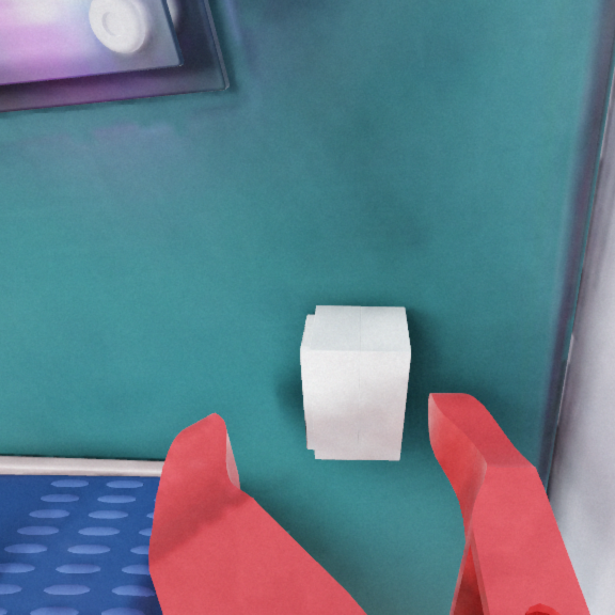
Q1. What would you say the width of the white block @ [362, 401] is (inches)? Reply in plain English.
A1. Maybe 0.8 inches.

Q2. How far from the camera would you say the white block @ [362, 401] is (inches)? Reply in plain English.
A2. Its depth is about 3.5 inches.

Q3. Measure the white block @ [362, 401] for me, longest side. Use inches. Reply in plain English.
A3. It's about 1.4 inches long.

